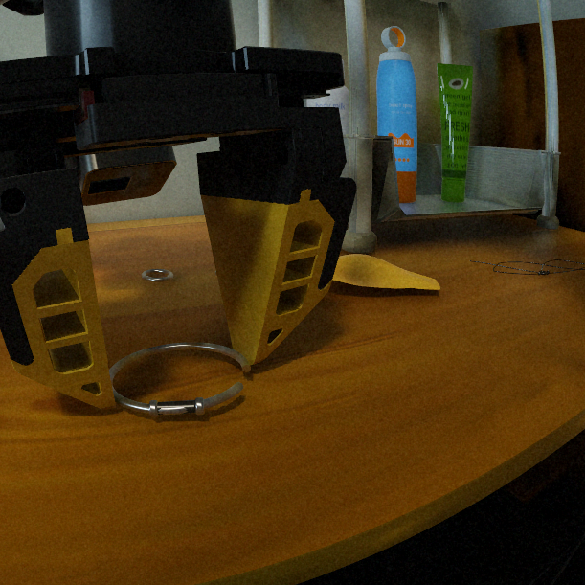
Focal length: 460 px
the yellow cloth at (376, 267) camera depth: 25.8 centimeters
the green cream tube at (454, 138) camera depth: 47.0 centimeters
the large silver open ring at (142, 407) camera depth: 12.5 centimeters
